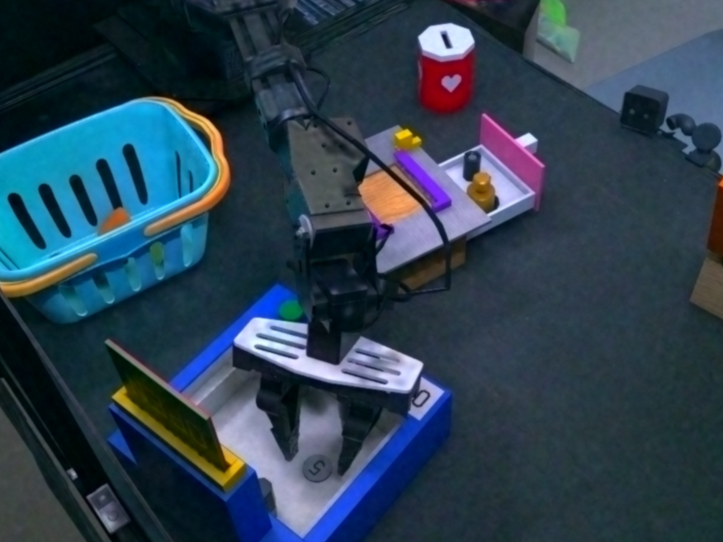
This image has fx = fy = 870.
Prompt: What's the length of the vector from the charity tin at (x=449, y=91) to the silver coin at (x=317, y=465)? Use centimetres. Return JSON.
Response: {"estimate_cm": 52.2}

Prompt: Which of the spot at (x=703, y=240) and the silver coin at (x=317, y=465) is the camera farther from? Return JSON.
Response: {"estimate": "spot at (x=703, y=240)"}

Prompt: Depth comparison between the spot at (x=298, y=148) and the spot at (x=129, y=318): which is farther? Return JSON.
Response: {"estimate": "spot at (x=129, y=318)"}

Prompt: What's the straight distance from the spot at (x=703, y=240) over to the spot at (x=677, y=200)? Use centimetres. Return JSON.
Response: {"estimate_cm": 6.2}

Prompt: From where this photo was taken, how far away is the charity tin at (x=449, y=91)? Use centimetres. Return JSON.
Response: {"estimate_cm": 107.3}

